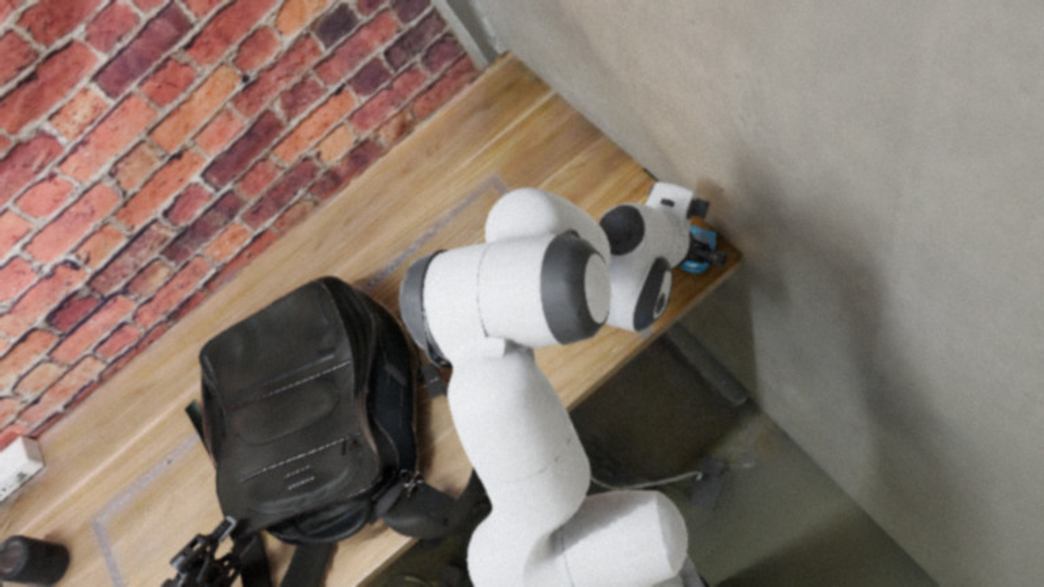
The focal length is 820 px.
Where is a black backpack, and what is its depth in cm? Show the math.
Location: (313, 470)
Endpoints: (279, 297), (360, 529)
Apparent size = √((360 - 279)² + (529 - 297)²) = 246 px
True size ≈ 43.0 cm
Depth = focal length · true size / apparent size = 820 · 43.0 / 246 = 143.3 cm
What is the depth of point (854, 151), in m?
0.873
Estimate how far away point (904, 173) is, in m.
0.820
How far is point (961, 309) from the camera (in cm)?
91.2
